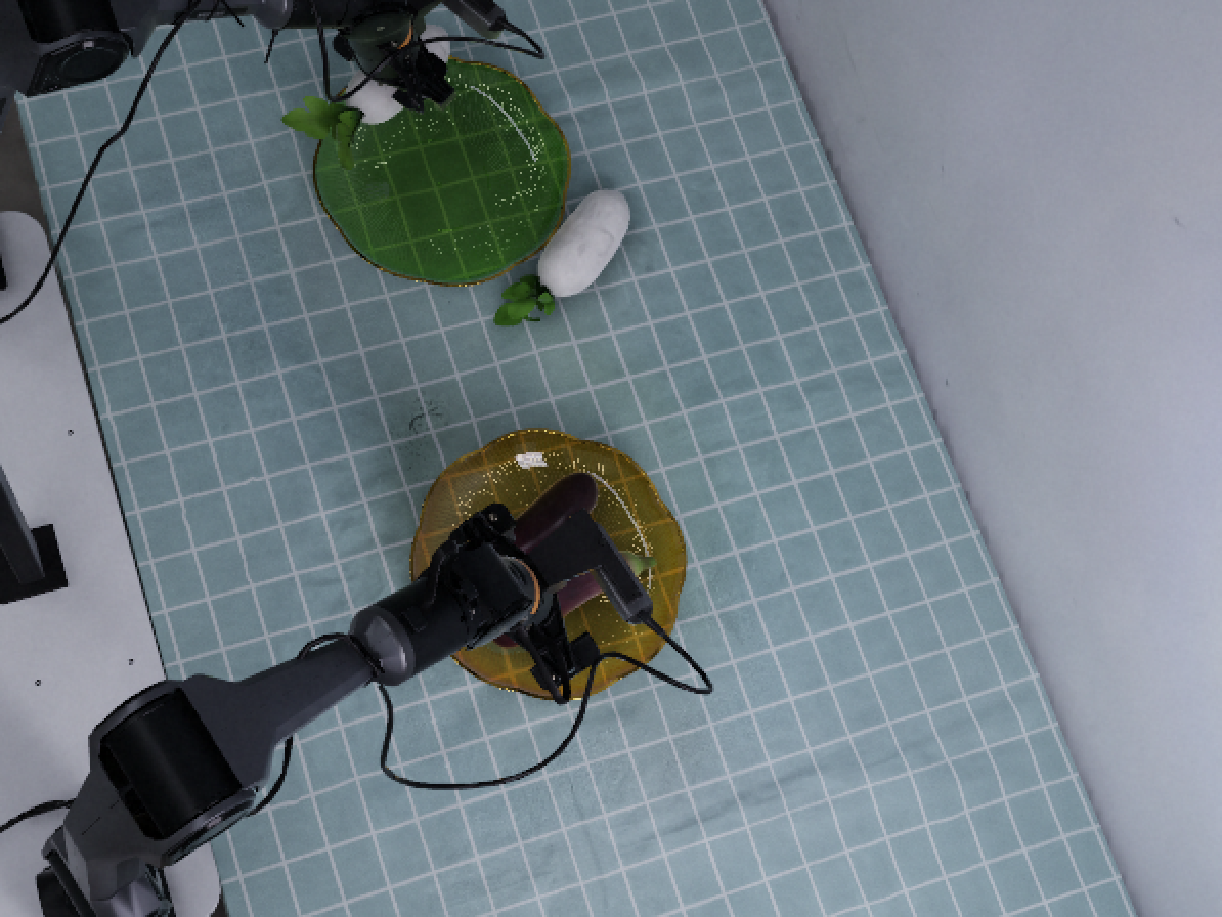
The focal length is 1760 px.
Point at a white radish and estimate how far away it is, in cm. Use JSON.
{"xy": [588, 228], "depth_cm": 167.5}
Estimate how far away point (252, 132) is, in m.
1.722
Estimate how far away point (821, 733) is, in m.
1.592
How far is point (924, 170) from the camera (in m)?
1.627
